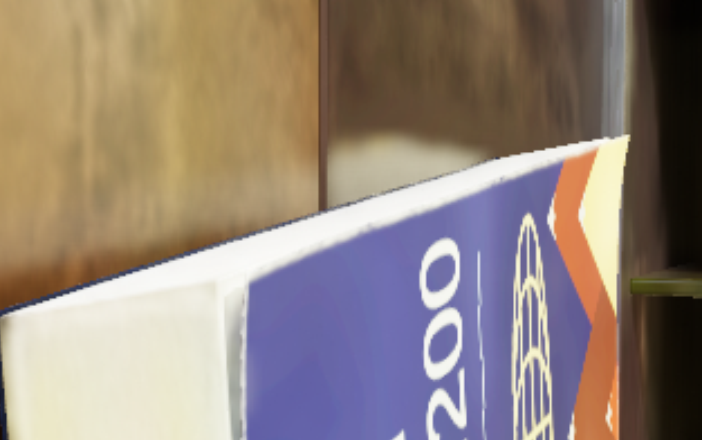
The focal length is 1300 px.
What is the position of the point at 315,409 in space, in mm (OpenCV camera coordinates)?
(-4, 22, 149)

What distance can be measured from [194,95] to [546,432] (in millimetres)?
102

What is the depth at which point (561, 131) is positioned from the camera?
377mm

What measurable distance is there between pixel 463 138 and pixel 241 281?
165 millimetres

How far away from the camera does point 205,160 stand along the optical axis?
0.642 feet

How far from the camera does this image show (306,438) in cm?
14.7

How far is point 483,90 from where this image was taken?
308 mm

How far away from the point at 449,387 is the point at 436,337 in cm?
1.0

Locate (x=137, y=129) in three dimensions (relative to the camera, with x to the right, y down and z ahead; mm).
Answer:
(-30, -13, 183)

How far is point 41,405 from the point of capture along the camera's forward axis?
0.463 ft

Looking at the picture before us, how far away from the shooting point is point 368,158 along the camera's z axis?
243mm

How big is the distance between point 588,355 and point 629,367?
17.2 centimetres

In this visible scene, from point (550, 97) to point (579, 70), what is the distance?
36 millimetres

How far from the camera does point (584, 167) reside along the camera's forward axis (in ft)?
0.90

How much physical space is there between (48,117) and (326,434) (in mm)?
55

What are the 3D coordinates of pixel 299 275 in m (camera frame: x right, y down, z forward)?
(-0.006, 0.006, 0.144)

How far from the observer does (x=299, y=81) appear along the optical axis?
21.8 cm

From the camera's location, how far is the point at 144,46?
0.603 feet
